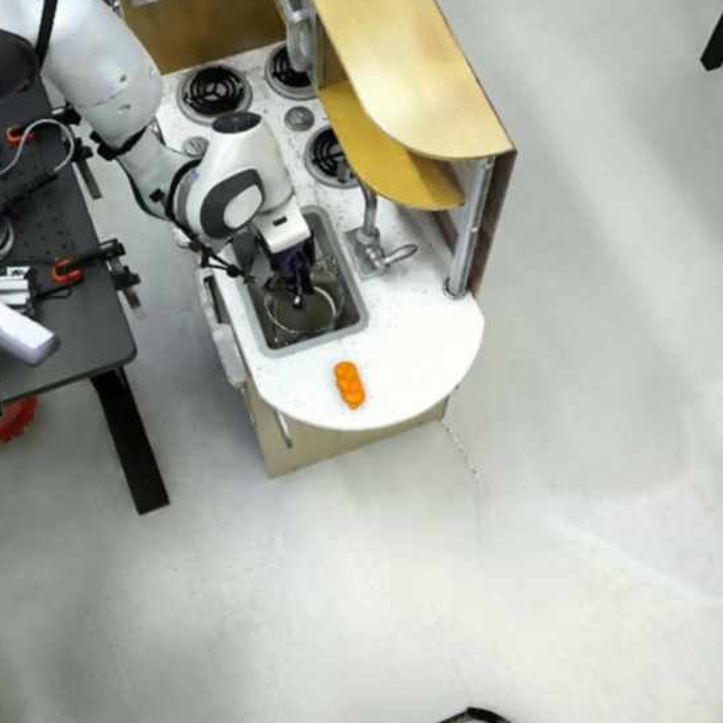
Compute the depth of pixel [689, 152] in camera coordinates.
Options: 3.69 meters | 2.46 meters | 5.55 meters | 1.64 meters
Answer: 2.46 meters
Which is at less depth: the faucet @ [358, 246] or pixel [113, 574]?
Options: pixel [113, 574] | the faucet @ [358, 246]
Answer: the faucet @ [358, 246]
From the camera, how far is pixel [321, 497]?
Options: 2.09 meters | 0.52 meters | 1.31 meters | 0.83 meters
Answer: 2.09 meters
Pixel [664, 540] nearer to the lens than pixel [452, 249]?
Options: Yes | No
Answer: No
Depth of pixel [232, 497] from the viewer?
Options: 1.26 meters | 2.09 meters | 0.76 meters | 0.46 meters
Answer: 2.09 meters
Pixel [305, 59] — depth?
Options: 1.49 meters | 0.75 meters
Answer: 1.49 meters
